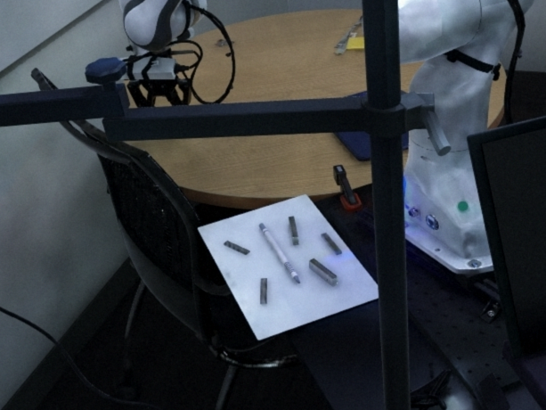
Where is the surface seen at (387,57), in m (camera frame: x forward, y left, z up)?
(0.596, -0.089, 0.114)

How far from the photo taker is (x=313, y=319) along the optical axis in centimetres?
110.0

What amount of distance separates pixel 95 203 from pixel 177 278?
75.4 centimetres

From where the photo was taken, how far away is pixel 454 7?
0.944 meters

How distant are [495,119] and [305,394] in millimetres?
851

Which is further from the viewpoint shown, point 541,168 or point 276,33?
point 276,33

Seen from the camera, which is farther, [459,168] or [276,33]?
[276,33]

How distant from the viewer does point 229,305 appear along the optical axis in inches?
62.67

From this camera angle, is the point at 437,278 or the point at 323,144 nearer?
the point at 437,278

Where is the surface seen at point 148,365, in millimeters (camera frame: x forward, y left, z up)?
(2110, 346, -447)

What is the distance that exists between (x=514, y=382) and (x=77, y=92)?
0.642 metres

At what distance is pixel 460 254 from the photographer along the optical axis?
3.571 feet

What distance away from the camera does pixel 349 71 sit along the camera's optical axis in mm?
1826

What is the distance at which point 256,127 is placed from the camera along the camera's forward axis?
25.76 inches

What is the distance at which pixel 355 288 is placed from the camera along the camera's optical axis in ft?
3.755

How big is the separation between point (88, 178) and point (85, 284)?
1.011 feet

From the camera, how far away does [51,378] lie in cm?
207.4

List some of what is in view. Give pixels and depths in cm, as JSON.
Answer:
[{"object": "grey metal block", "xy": [329, 274], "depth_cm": 115.3}, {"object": "black mesh chair", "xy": [202, 300], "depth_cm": 144.7}, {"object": "white stylus", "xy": [279, 250], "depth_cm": 122.1}]
